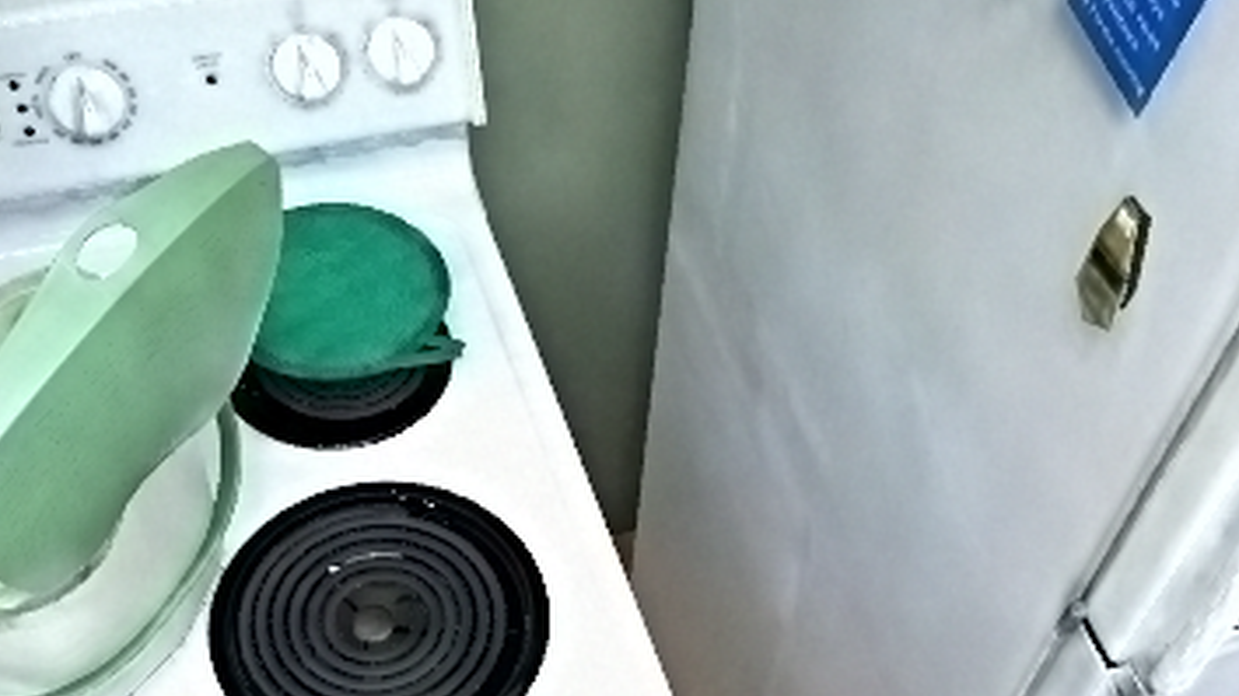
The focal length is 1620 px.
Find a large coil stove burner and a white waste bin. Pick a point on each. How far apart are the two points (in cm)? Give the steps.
Large coil stove burner: pixel (372, 683), depth: about 116.7 cm
White waste bin: pixel (61, 512), depth: about 84.6 cm
Offset in the image plane: about 13.8 cm
Depth offset = 116.7 - 84.6 = 32.1 cm
Total distance = sqrt(offset in the image plane^2 + depth offset^2) = sqrt(13.8^2 + 32.1^2) = 34.9 cm
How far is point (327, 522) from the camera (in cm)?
122.8
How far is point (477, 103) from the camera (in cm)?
130.8
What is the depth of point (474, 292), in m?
1.379
